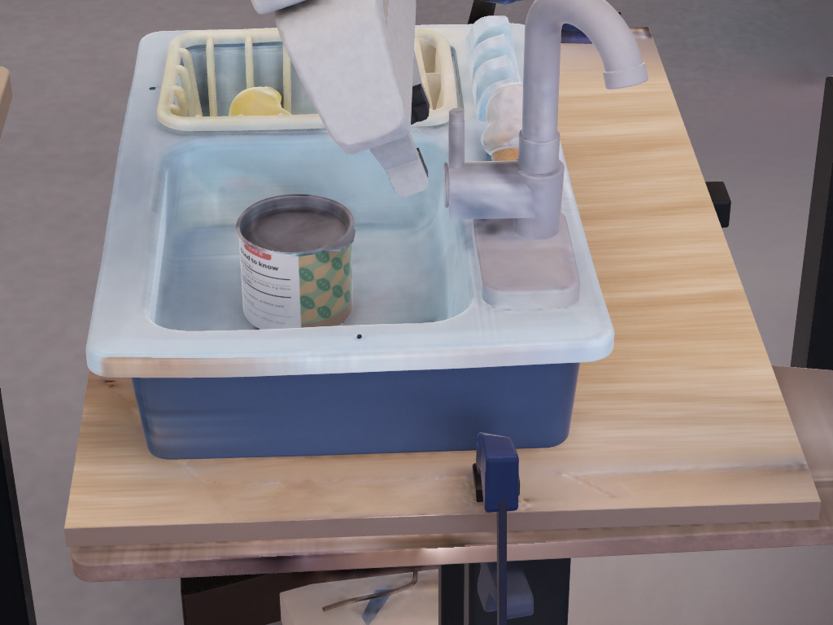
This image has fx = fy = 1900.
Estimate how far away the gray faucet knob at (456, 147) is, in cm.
102.8
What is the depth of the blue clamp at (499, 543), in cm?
101.6
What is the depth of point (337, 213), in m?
1.081
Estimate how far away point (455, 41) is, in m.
1.265
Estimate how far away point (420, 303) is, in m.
1.097
